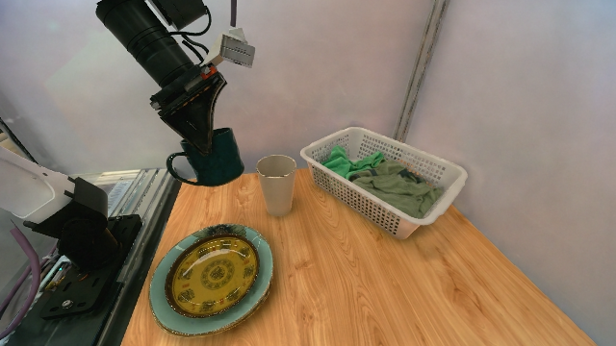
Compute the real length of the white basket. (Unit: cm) Approx. 35.8 centimetres.
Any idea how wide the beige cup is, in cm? Approx. 7.4 centimetres.
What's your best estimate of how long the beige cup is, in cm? Approx. 14.4 centimetres.
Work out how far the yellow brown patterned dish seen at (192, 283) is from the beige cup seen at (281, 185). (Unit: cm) Approx. 23.0 centimetres.
